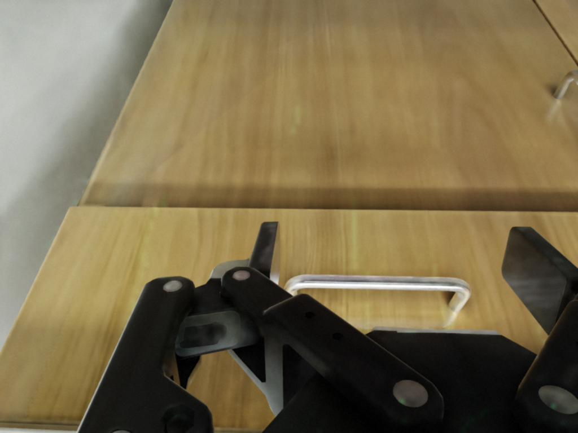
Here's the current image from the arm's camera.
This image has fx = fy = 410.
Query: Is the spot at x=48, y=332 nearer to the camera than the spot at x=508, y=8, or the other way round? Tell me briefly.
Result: the spot at x=48, y=332
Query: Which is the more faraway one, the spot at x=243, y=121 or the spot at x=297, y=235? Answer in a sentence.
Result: The farther one is the spot at x=243, y=121.
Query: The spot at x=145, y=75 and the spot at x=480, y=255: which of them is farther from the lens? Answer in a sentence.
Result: The more distant is the spot at x=145, y=75.
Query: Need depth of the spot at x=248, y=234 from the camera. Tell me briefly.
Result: About 29.1 centimeters from the camera.
